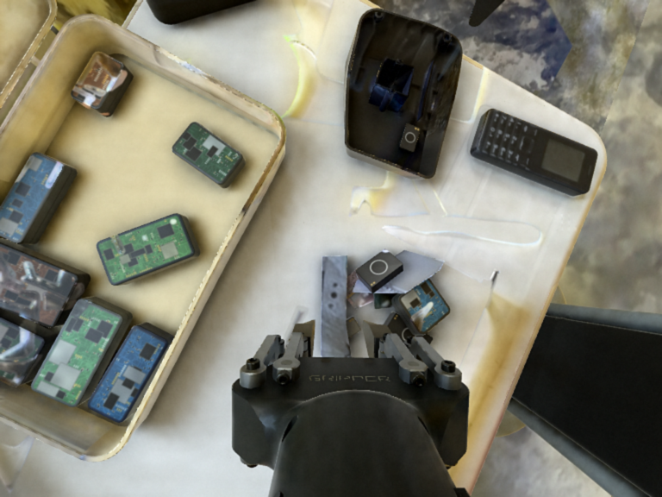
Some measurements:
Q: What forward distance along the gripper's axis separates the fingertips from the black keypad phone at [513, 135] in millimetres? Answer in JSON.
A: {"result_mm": 51}
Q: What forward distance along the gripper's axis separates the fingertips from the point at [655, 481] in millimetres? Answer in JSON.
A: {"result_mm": 18}
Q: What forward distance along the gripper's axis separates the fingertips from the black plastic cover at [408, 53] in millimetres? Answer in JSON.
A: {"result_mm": 52}
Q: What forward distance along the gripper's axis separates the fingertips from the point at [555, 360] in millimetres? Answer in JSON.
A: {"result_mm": 189}
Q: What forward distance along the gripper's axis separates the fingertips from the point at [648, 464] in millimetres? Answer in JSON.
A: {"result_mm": 28}
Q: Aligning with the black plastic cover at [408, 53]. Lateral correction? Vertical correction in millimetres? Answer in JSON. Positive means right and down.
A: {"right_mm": 67, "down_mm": -240}
